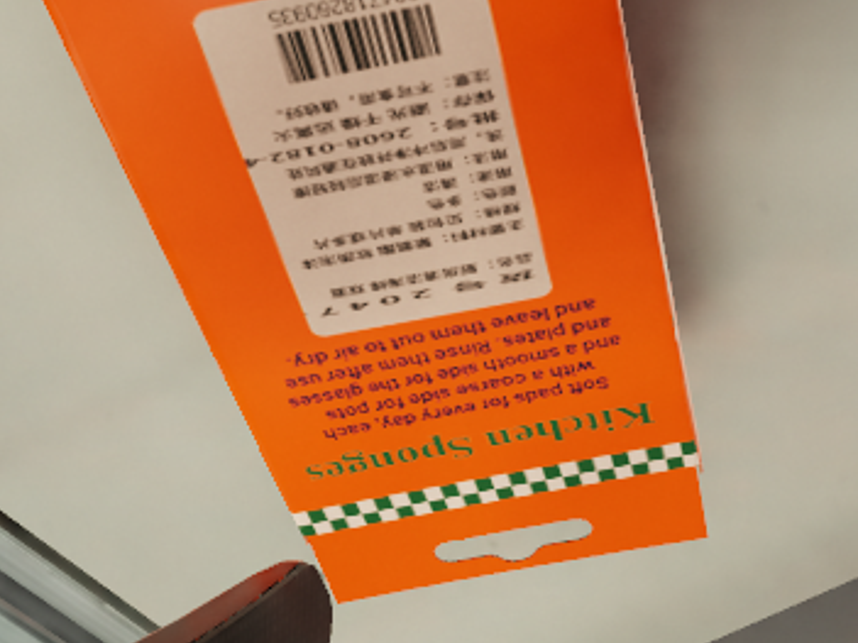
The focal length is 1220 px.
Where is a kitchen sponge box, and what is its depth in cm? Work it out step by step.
Location: (336, 196)
Opposite edges: (154, 231), (644, 147)
Size in the image = √((644 - 154)² + (231 - 147)²) = 497 px
Physical size ≈ 6.9 cm
Distance from the camera = focal length × physical size / size in the image = 1220 × 6.9 / 497 = 16.9 cm
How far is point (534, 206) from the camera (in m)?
0.173
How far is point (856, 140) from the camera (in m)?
0.223
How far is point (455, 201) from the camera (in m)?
0.171
